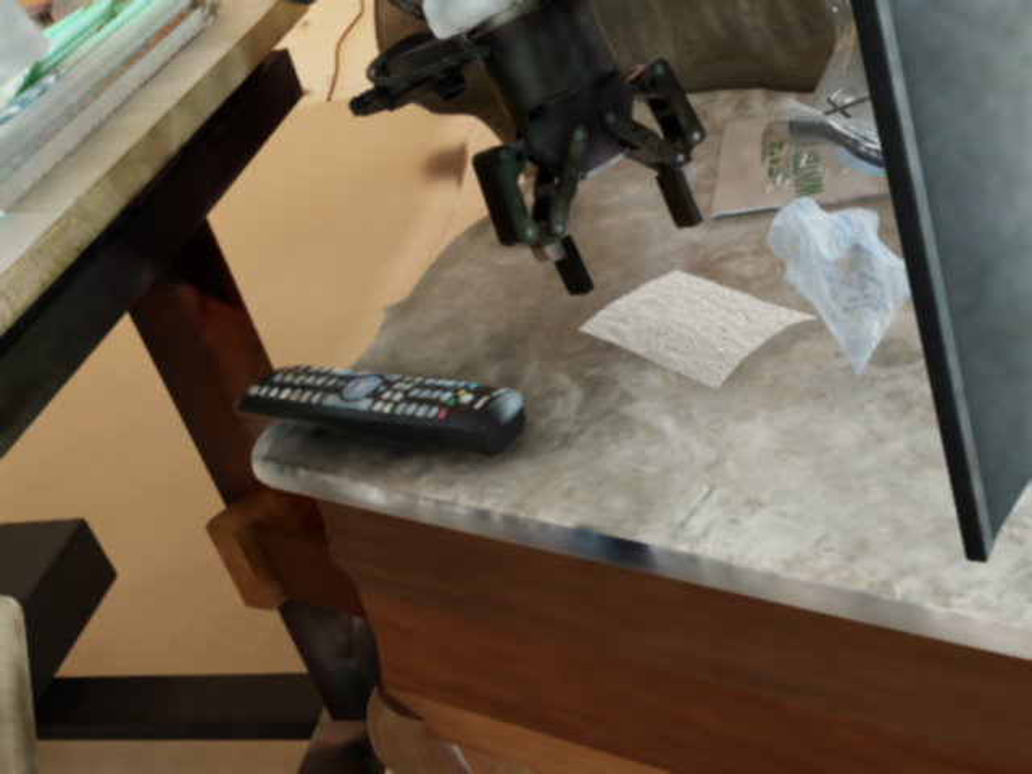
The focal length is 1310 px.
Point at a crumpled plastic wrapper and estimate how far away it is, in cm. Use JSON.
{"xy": [847, 255], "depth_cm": 76.7}
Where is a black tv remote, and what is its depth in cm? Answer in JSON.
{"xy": [286, 395], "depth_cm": 82.7}
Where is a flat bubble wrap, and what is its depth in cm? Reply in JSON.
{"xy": [702, 347], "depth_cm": 76.7}
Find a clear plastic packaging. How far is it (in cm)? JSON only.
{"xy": [798, 129], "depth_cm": 82.8}
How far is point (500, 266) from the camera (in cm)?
94.1
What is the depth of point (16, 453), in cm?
205.2
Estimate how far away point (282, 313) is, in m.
2.218
